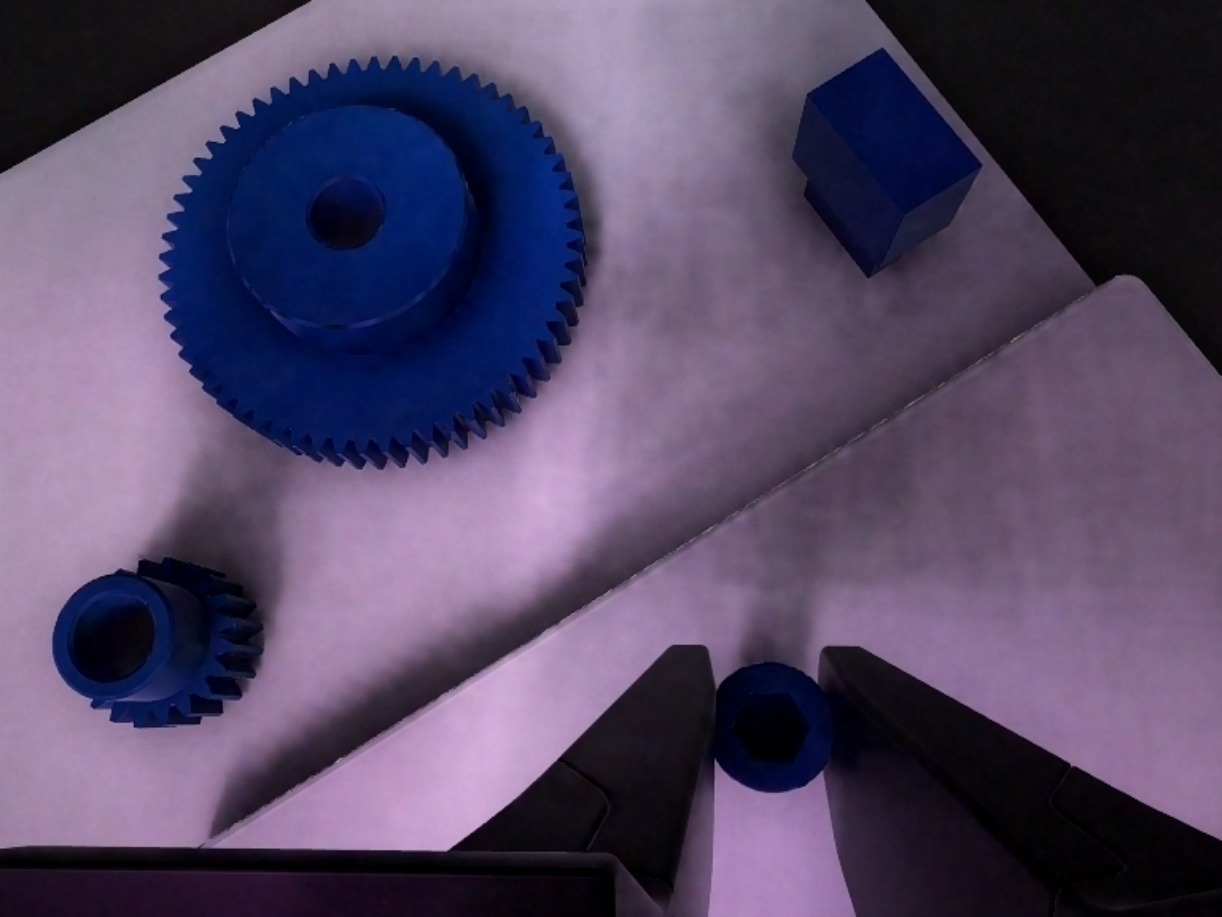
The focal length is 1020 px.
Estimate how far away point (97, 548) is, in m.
0.150
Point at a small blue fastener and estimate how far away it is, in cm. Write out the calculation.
Location: (759, 726)
Edges: (774, 662), (774, 794)
Size in the image = 794 - 662 = 132 px
Physical size ≈ 1.3 cm
Distance from the camera = focal length · physical size / size in the image = 1020 · 1.3 / 132 = 10.0 cm
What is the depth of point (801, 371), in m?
0.150
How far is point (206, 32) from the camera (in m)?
0.177
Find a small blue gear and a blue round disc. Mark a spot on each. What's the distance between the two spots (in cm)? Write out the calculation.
Small blue gear: at (174, 656), depth ≈ 12.6 cm
Blue round disc: at (331, 252), depth ≈ 13.6 cm
Difference across the image ≈ 5.5 cm
Depth difference = 13.6 - 12.6 = 1.0 cm
Total distance = √(difference across the image² + depth difference²) = √(5.5² + 1.0²) = 5.6 cm
